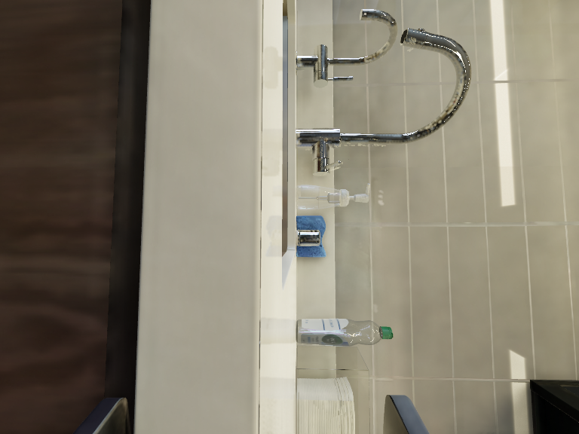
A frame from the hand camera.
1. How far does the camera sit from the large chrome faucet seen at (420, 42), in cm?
47.3 cm.
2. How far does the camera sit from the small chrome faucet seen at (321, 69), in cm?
62.0 cm.
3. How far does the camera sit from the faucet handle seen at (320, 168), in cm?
61.0 cm.
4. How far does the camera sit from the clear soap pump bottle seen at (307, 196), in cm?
59.9 cm.
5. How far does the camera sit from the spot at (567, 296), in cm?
64.4 cm.
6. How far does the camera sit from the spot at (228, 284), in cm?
7.8 cm.
